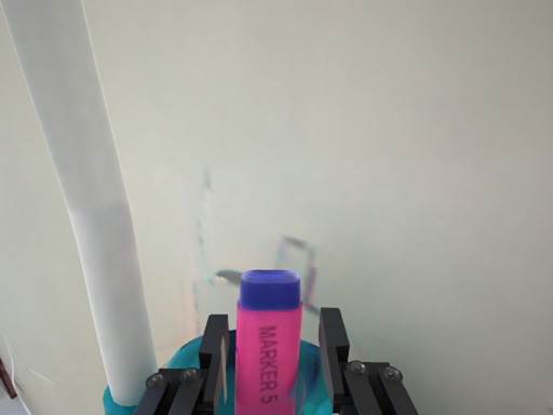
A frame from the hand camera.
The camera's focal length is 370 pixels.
For this photo, is point <256, 346> or point <78, 55> closer to the camera?
Answer: point <78, 55>
For this photo, is point <7, 7> or the pink highlighter seen at <279, 353> closer to the camera?
Answer: point <7, 7>
For this photo, is point <256, 300> or point <67, 8> closer to the camera?
Answer: point <67, 8>
